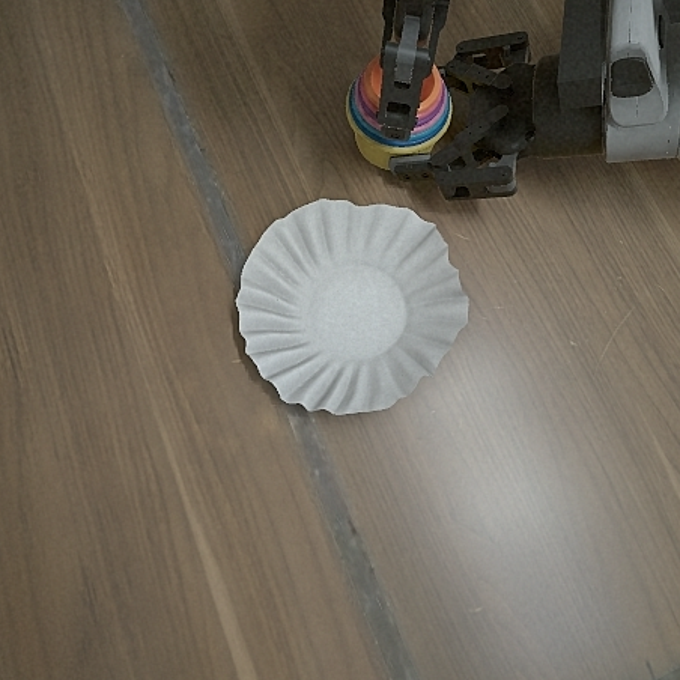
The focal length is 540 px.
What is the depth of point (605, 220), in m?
0.473
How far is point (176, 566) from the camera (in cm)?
38.3
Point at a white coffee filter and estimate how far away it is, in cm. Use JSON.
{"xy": [333, 280], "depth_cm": 44.2}
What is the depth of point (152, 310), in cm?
43.1
